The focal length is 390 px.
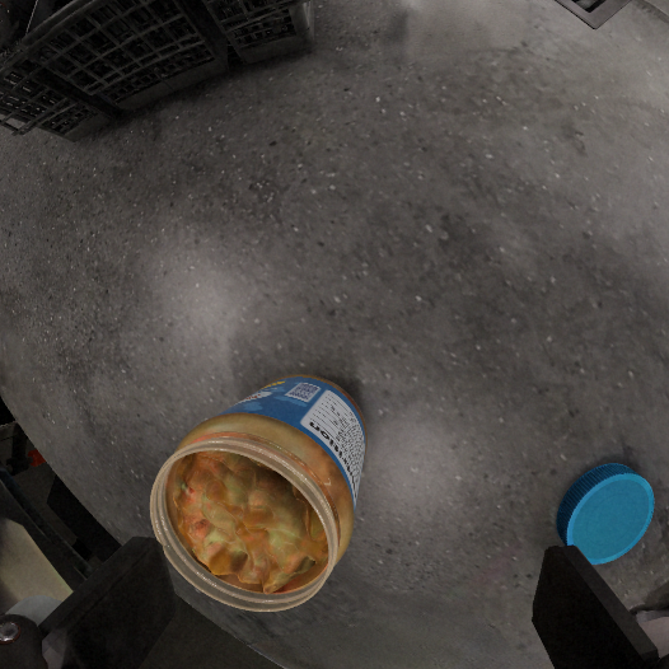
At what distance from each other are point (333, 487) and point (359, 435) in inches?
2.66

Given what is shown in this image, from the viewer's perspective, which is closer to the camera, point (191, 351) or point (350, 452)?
point (350, 452)

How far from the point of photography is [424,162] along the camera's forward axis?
21.6cm

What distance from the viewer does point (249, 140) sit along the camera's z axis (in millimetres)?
231

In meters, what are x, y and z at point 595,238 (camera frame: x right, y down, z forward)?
(0.160, -0.063, 0.202)

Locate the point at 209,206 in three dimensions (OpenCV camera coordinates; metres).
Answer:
(-0.082, -0.082, 0.237)

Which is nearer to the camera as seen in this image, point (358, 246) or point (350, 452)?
point (350, 452)

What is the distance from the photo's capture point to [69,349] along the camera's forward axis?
0.856 ft

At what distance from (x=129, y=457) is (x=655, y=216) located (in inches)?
16.17

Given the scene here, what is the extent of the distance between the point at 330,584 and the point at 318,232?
0.778ft

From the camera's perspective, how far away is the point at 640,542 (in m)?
0.204

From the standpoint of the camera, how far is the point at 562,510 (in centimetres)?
20.8

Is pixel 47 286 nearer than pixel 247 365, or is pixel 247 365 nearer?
pixel 247 365

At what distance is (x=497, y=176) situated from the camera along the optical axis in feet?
0.690

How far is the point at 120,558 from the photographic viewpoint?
0.065 metres

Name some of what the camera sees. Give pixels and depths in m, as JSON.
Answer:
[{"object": "peanut butter jar", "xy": [241, 508], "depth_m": 0.131}, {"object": "blue jar lid", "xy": [594, 505], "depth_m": 0.194}]

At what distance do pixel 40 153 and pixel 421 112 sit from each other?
0.321 meters

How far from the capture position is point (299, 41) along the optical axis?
0.213 m
